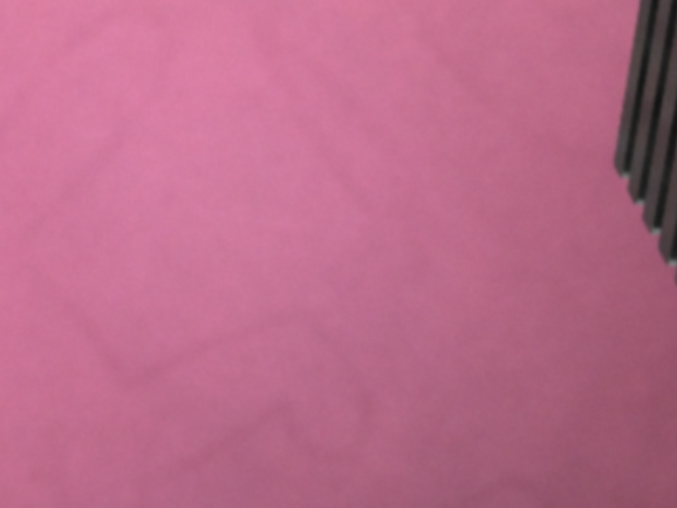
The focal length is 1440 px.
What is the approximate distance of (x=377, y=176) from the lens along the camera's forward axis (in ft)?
0.767

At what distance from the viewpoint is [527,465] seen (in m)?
0.236

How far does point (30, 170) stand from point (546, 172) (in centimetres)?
8.3

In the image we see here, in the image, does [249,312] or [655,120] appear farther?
[249,312]

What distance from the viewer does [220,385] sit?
0.232 m

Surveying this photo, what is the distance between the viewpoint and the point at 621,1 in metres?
0.236

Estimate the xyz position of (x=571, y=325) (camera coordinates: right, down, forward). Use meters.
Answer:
(0.037, 0.011, 0.237)

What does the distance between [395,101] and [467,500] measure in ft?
0.214

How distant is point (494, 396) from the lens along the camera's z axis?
0.236m

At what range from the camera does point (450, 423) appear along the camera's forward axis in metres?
0.235

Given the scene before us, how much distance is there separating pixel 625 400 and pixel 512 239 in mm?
32

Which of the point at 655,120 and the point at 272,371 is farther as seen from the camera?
the point at 272,371

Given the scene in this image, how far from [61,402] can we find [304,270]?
0.044 m

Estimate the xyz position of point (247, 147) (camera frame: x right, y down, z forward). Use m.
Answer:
(-0.015, -0.017, 0.232)

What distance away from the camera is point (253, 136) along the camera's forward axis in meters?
0.232

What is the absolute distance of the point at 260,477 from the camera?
0.232 meters

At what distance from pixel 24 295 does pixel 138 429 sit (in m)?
0.028

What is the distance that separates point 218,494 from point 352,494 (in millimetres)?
21

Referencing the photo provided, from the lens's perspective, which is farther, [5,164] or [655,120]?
[5,164]

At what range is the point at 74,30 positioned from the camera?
229 mm

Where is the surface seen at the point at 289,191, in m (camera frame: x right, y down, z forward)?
(-0.008, -0.010, 0.232)
